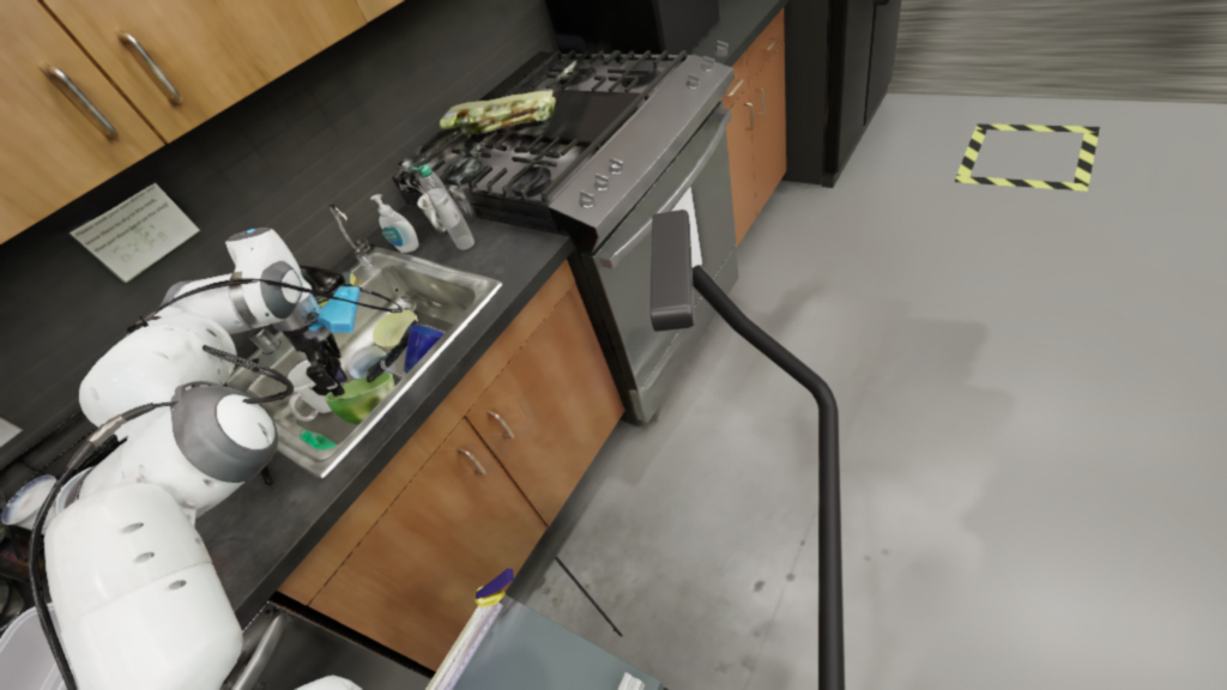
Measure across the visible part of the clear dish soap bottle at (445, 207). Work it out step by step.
Actual size ≈ 22.5 cm
Edges: (419, 167), (470, 247)
Apparent size = √((470 − 419)² + (247 − 167)²) = 95 px
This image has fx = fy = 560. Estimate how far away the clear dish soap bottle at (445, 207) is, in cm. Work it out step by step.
Depth = focal length × actual size ÷ apparent size = 560 × 22.5 ÷ 95 = 132.6 cm
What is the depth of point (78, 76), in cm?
82.6
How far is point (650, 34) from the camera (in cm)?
176.4
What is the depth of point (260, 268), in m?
0.898
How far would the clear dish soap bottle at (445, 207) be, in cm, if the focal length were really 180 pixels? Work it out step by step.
Depth = focal length × actual size ÷ apparent size = 180 × 22.5 ÷ 95 = 42.6 cm
